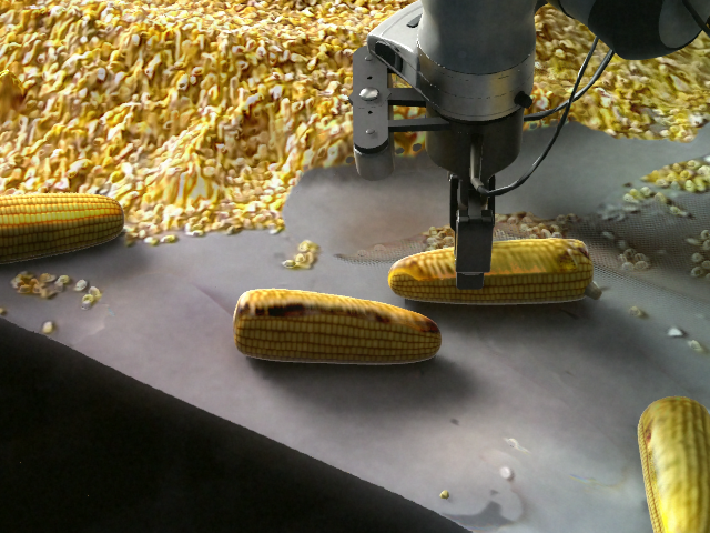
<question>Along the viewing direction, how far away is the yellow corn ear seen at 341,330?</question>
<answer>around 1.76 meters</answer>
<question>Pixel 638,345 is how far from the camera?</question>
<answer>around 1.81 meters</answer>
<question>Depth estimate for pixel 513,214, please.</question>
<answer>around 1.95 meters</answer>
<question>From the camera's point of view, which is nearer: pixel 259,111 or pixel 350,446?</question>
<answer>pixel 350,446</answer>
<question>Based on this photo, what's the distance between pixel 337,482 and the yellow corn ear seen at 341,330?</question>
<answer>around 0.14 meters</answer>
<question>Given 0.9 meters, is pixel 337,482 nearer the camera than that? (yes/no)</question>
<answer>no</answer>
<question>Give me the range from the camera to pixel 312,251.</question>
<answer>around 1.90 meters</answer>
